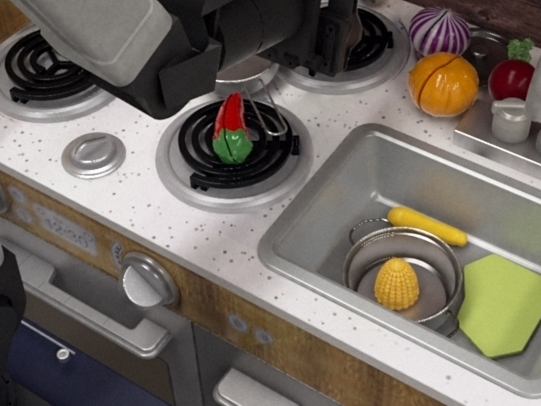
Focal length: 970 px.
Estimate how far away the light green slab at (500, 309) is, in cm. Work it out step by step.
Real size ≈ 6.4 cm
Edge pixels: (464, 291), (536, 327)
Size in pixels = √((536 - 464)² + (327 - 291)²) = 80 px
Distance = focal length · real size / size in pixels = 970 · 6.4 / 80 = 77.6 cm
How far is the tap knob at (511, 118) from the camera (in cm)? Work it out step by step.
Real size ≈ 3.9 cm
Edge pixels: (511, 97), (511, 142)
Size in pixels = 142 - 97 = 45 px
Distance = focal length · real size / size in pixels = 970 · 3.9 / 45 = 84.1 cm
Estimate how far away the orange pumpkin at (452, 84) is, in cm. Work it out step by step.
Real size ≈ 6.3 cm
Edge pixels: (407, 84), (478, 84)
Size in pixels = 478 - 407 = 71 px
Distance = focal length · real size / size in pixels = 970 · 6.3 / 71 = 86.1 cm
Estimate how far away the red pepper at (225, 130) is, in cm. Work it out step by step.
Real size ≈ 2.7 cm
Edge pixels: (214, 133), (245, 125)
Size in pixels = √((245 - 214)² + (133 - 125)²) = 32 px
Distance = focal length · real size / size in pixels = 970 · 2.7 / 32 = 81.8 cm
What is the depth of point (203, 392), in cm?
91.5
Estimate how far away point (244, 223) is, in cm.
79.8
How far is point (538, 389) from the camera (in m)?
0.678
